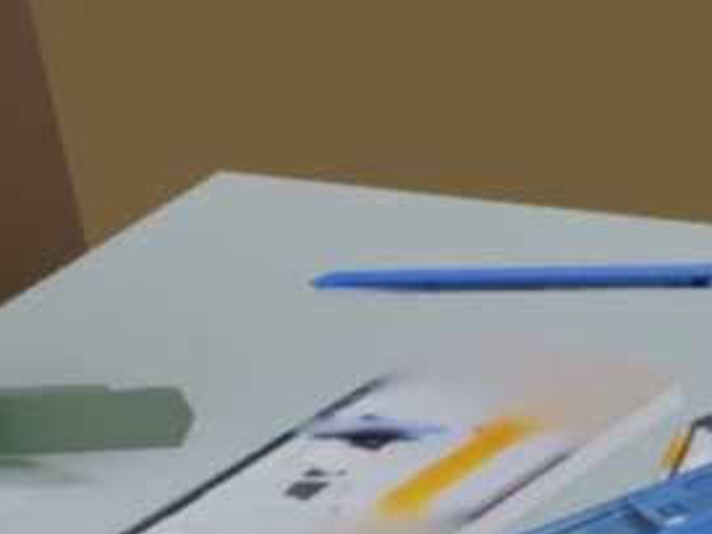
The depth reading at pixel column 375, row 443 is 83.6cm.
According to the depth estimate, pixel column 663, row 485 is 75.7cm from the camera.
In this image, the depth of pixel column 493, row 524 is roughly 79.0cm.
